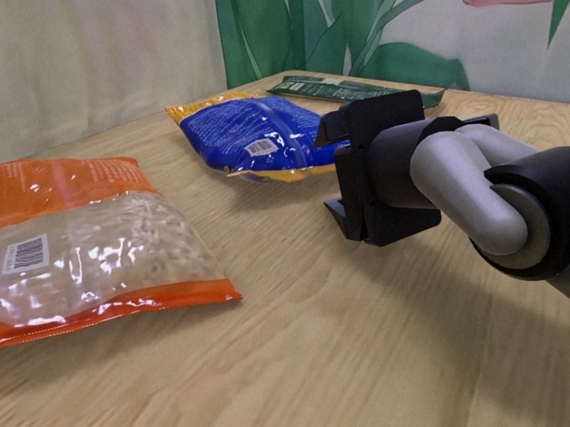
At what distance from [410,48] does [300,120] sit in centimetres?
43.6

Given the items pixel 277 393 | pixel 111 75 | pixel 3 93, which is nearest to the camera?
pixel 277 393

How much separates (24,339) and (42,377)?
28 mm

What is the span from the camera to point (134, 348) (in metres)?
0.244

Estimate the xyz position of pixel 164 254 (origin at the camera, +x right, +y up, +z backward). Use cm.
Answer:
(-8.0, -2.7, -26.9)

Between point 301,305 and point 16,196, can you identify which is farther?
point 16,196

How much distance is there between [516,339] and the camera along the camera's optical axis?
245 mm

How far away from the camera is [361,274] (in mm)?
300

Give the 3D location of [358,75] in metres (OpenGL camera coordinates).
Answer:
(0.154, 0.289, -0.847)

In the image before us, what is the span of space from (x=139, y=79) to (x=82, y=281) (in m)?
0.444

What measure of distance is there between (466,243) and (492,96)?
1.604 feet

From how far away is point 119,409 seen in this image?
0.210 m

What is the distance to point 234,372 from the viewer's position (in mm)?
228

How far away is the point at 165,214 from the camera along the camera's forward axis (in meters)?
0.311

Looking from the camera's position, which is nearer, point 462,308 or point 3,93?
point 462,308

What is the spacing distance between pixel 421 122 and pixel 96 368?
0.241m

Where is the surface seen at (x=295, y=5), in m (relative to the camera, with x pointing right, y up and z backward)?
(0.023, 0.443, -0.862)

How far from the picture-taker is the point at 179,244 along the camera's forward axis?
28.2 cm

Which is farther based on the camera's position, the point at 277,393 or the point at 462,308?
the point at 462,308

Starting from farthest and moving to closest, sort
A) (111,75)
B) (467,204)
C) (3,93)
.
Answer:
(111,75) → (3,93) → (467,204)

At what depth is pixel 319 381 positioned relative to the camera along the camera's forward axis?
0.223m

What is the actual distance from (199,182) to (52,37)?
0.258 meters

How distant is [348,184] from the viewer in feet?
0.958
